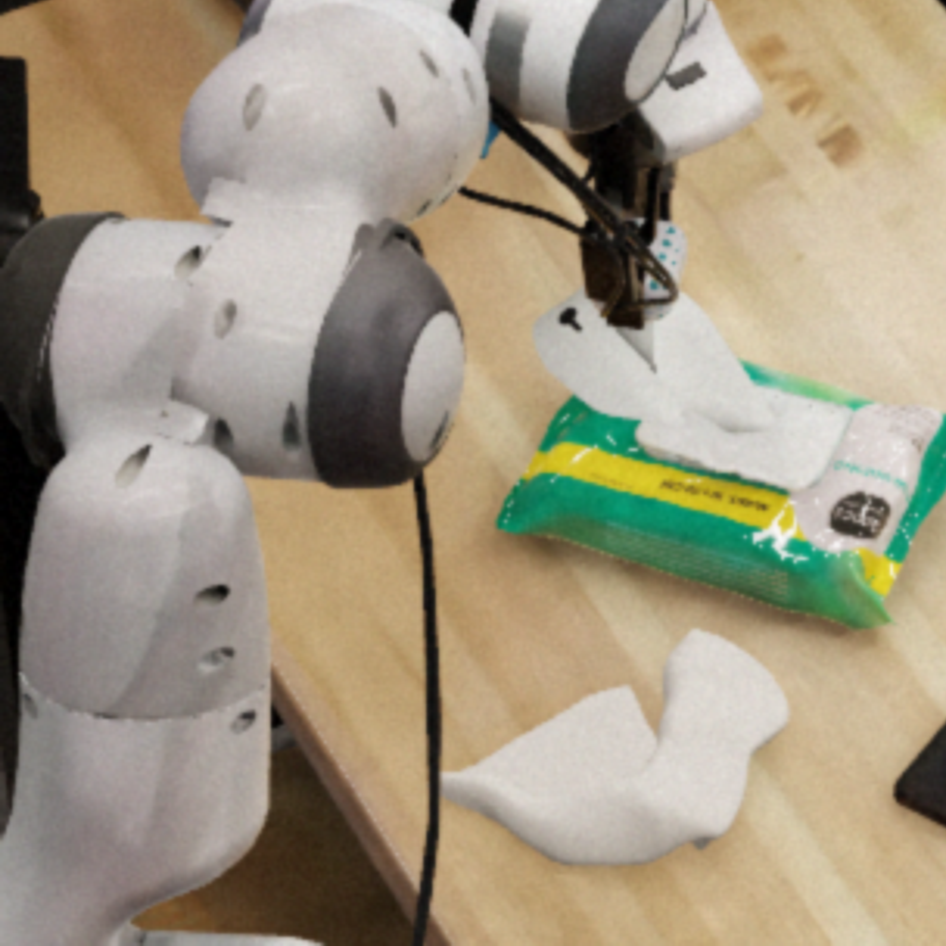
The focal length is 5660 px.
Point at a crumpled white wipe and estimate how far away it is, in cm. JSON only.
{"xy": [683, 776], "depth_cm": 304.8}
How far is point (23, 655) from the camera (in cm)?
248.7
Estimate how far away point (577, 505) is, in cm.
318.4
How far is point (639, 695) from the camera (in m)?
3.139
